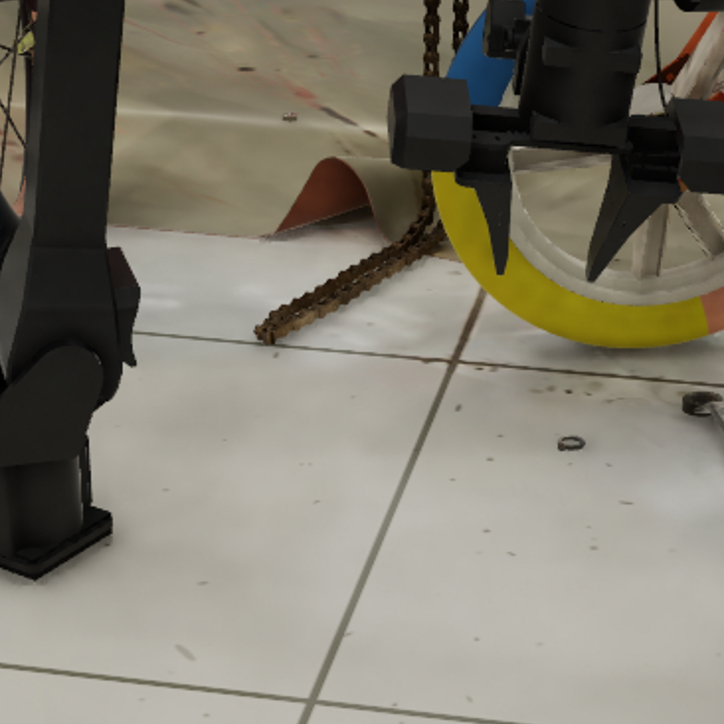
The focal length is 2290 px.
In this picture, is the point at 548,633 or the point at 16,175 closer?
the point at 548,633

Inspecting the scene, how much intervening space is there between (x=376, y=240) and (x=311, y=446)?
32.0 cm

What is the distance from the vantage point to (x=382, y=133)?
175.7 centimetres

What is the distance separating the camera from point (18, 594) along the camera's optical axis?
1145 mm

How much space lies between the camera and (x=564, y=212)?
5.349 ft

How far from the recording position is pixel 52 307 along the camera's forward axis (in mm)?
1104

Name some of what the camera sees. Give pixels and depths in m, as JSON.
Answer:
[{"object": "rusty brown chain", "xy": [266, 331], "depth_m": 1.427}]

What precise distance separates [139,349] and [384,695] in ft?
1.375

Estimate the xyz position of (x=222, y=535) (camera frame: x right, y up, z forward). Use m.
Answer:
(-0.073, -0.091, 1.202)

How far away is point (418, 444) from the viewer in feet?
4.265

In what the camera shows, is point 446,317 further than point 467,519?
Yes

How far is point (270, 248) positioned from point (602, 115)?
1.484 feet

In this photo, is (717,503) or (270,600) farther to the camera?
(717,503)

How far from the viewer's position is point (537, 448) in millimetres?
1296

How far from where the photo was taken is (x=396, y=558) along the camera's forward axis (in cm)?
117.9

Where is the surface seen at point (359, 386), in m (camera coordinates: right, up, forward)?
(-0.002, -0.015, 1.369)

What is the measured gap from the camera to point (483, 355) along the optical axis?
1.412 metres

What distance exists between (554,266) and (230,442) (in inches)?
9.13
